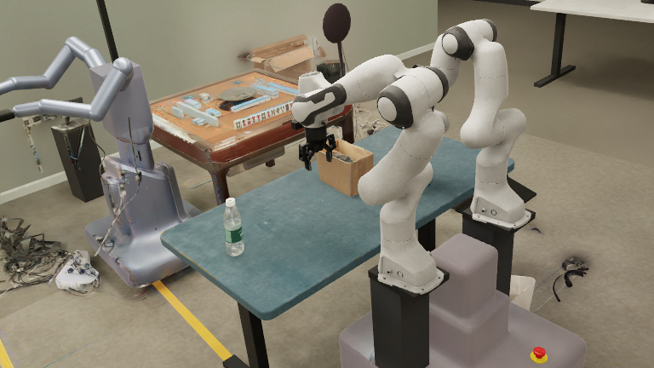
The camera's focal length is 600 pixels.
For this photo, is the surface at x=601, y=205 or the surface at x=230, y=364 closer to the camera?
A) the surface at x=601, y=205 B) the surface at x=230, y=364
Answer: B
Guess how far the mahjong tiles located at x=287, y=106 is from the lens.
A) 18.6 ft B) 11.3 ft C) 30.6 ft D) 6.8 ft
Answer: B
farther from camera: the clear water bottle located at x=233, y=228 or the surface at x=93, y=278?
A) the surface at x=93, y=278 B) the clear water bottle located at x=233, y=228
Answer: A
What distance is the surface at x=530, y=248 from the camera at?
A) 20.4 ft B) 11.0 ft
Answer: B
